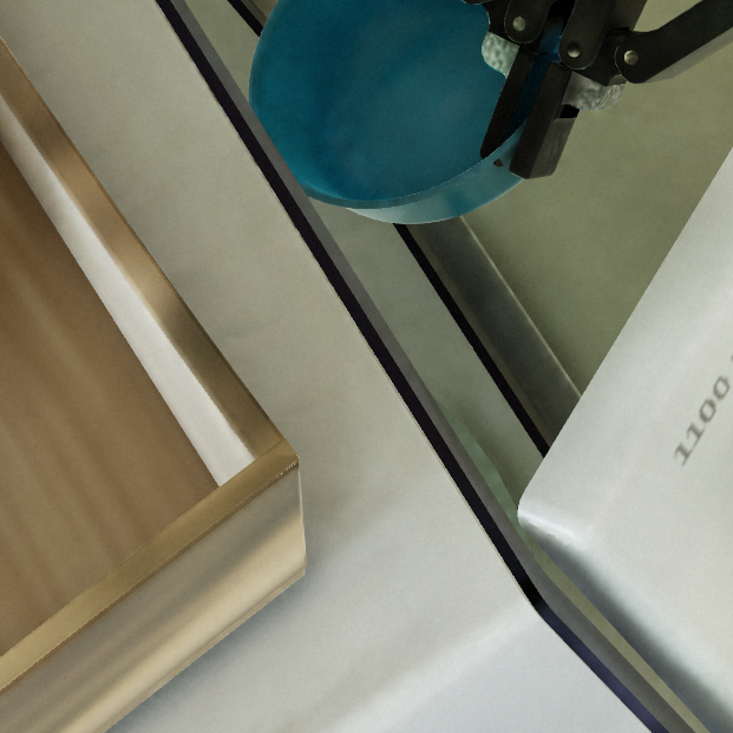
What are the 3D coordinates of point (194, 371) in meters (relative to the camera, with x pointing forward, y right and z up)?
(0.917, -0.042, -0.001)

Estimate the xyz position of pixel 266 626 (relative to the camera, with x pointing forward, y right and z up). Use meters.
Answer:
(0.949, -0.025, -0.065)

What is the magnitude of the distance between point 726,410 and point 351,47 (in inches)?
13.82

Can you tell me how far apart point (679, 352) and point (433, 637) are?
0.092 meters

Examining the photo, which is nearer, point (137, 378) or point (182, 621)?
point (182, 621)

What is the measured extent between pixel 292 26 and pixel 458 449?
12.20 inches

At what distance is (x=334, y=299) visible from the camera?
3.235 ft

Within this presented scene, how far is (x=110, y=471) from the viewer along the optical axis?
0.983 meters

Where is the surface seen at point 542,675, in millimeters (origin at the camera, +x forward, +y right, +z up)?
(937, 43, -76)

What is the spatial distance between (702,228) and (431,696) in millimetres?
135

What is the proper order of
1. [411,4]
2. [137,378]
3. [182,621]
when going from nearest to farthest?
[182,621] → [137,378] → [411,4]

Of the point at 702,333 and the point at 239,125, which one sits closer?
the point at 702,333

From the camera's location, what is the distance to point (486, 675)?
92.6 cm

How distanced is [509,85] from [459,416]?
133mm

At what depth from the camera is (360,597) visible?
940mm

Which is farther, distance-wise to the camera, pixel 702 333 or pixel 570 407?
pixel 570 407

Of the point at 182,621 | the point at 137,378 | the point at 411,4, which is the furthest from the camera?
the point at 411,4

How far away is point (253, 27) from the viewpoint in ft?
4.296

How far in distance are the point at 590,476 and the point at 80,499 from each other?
14.1cm

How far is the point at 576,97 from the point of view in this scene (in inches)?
45.86

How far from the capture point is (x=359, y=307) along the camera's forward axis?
984mm

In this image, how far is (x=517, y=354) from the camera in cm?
130.6

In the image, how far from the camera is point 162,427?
3.221 ft
